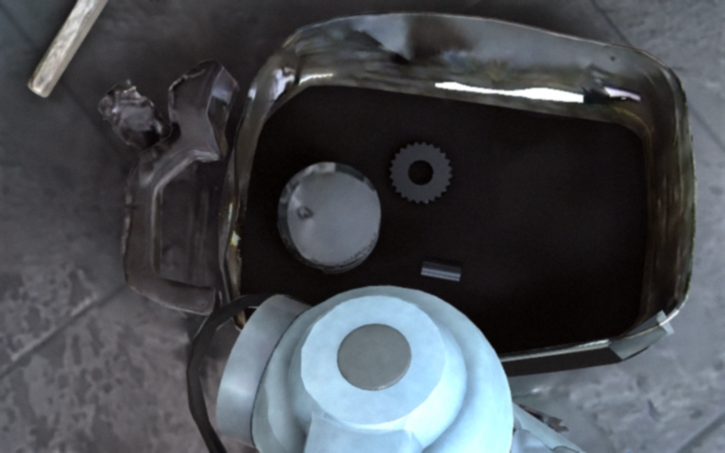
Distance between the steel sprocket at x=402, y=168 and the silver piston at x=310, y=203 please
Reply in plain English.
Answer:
Looks like 0.07 m.
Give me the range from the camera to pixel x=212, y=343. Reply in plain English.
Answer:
About 1.39 m.
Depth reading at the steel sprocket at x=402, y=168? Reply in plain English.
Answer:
Maybe 1.38 m.
